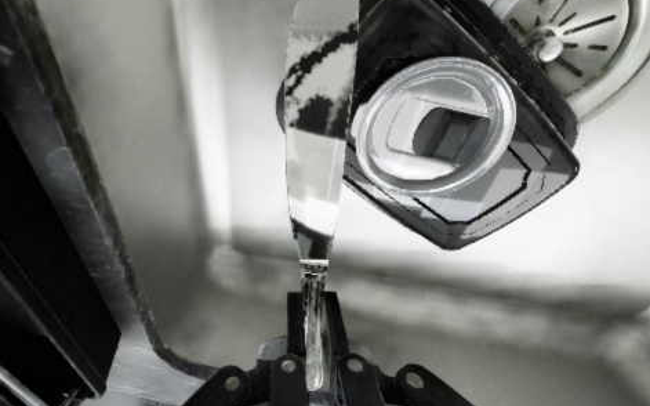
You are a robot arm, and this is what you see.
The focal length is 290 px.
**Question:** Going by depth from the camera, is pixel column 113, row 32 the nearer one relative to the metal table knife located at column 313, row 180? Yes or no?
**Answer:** No.

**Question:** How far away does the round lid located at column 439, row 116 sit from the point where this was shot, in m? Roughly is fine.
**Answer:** 0.20 meters.

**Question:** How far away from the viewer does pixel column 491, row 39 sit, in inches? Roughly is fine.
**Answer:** 9 inches.

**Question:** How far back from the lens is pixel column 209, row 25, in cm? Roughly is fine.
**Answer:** 22 centimeters.

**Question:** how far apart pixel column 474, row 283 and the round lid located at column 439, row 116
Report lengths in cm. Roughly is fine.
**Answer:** 24 centimeters.

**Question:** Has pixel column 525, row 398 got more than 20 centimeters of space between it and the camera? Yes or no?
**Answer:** Yes.

